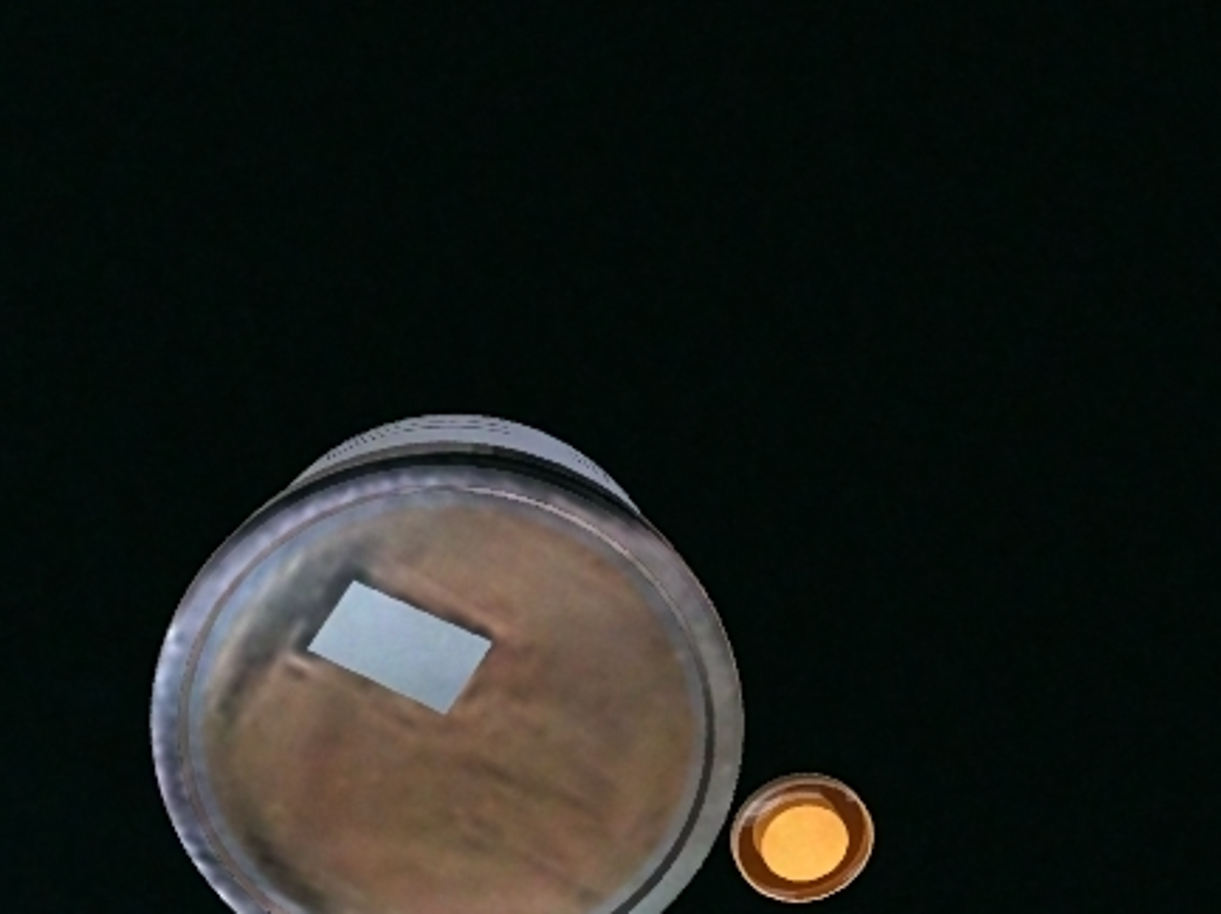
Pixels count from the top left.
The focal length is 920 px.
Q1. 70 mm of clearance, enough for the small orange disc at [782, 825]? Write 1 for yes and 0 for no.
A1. 1

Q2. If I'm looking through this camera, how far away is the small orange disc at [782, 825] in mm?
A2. 194 mm

